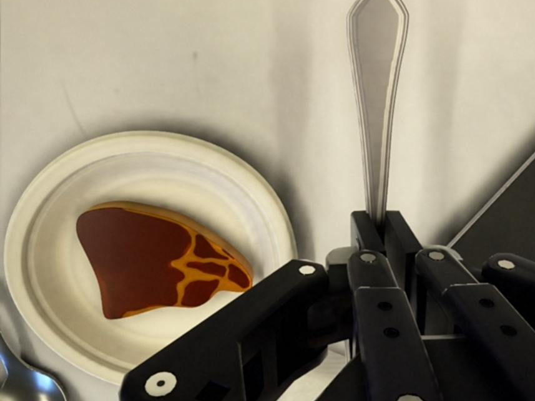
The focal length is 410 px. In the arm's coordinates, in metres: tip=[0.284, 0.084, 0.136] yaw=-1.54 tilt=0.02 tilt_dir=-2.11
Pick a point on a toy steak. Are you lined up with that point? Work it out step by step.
Toy steak: pixel (170, 262)
Going straight down, the gripper lands at: (351, 180)
Offset right in the picture: about -0.098 m
Offset up in the picture: about -0.038 m
Picture right, in the arm's axes = (cos(yaw), sin(yaw)) = (cos(-1.54), sin(-1.54)) = (0.031, -1.000)
Picture up, in the arm's axes = (-sin(yaw), cos(yaw)) = (1.000, 0.031)
Move = offset right * picture right + offset up * picture up = -0.098 * (0.031, -1.000) + (-0.038) * (1.000, 0.031) = (-0.041, 0.097) m
New position = tip + move = (0.284, 0.084) + (-0.041, 0.097) = (0.243, 0.181) m
Distance to move = sqrt((-0.041)^2 + 0.097^2) = 0.105 m
Lined up (within 0.02 m)? 0.105 >= 0.02, so no
